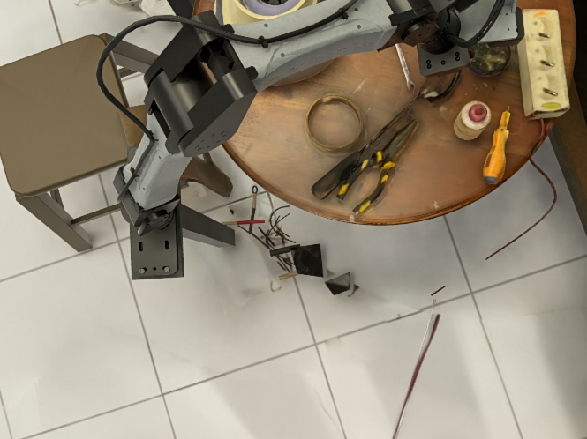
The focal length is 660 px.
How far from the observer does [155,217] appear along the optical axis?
0.884m

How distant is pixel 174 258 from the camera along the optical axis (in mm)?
1000

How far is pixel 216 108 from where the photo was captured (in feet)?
2.007

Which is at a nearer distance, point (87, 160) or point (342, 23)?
point (342, 23)

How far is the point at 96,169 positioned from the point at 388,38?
0.758 meters

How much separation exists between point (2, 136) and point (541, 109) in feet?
3.245

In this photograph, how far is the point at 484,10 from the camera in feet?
2.677

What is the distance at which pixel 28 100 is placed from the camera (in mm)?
1291

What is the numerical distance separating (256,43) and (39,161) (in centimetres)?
81.0

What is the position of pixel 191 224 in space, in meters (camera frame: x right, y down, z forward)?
(-0.183, 0.009, 1.177)

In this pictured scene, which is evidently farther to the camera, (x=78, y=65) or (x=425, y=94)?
(x=78, y=65)

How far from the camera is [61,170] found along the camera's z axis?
1.273m

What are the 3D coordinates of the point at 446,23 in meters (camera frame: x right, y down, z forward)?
(0.183, -0.235, 0.789)

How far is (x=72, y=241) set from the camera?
1612mm

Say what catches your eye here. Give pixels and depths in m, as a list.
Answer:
- cream power strip (538, 48): 0.980 m
- yellow black pliers (384, 160): 1.002 m
- brown tape roll (317, 102): 1.012 m
- cream glue bottle (475, 127): 0.935 m

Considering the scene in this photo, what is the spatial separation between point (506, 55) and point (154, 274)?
0.633m

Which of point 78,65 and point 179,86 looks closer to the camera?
point 179,86

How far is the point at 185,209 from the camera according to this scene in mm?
1143
